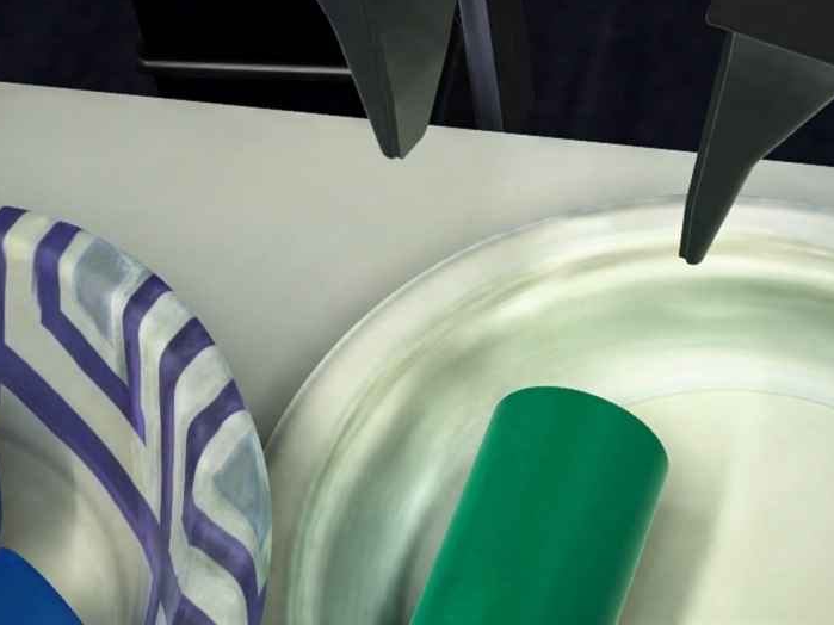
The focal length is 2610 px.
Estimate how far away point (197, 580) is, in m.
0.377
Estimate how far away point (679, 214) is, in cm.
44.1
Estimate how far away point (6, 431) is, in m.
0.437
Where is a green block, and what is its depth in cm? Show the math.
Pixel: (548, 542)
Edges: (461, 493), (638, 562)
Span in pixels = √((638 − 461)² + (562 − 493)²) = 190 px
True span ≈ 2.9 cm
Depth = focal length × true span ÷ span in pixels = 2610 × 2.9 ÷ 190 = 39.8 cm
